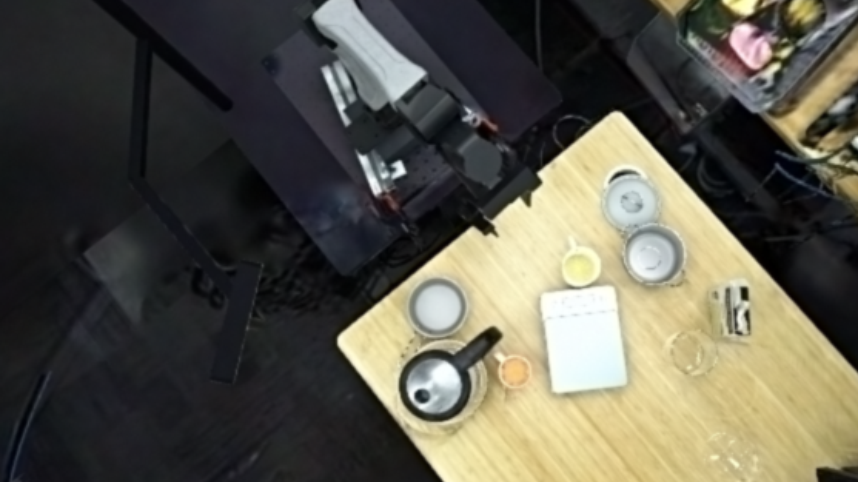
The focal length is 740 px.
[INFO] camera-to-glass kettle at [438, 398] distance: 123 cm
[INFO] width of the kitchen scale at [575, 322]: 15 cm
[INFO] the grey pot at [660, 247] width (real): 12 cm
